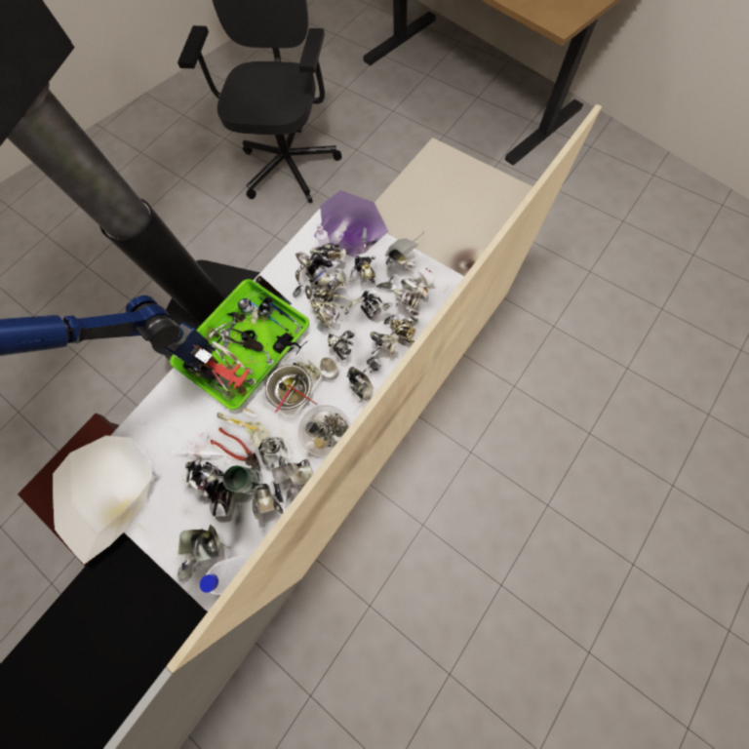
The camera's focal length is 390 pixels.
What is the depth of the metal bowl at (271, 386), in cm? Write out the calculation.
Real span ≈ 13.9 cm
Opposite edges: (265, 391), (309, 376)
Apparent span = sqrt((309 - 265)^2 + (391 - 376)^2) = 46 px
Depth = focal length * real span / apparent span = 390 * 13.9 / 46 = 117.8 cm
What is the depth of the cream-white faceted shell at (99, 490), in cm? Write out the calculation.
Real span ≈ 32.5 cm
Opposite edges: (54, 527), (144, 455)
Apparent span = sqrt((144 - 54)^2 + (527 - 455)^2) = 115 px
Depth = focal length * real span / apparent span = 390 * 32.5 / 115 = 110.2 cm
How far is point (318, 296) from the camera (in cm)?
127.5
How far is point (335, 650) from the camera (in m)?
1.620
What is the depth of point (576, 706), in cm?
151.4
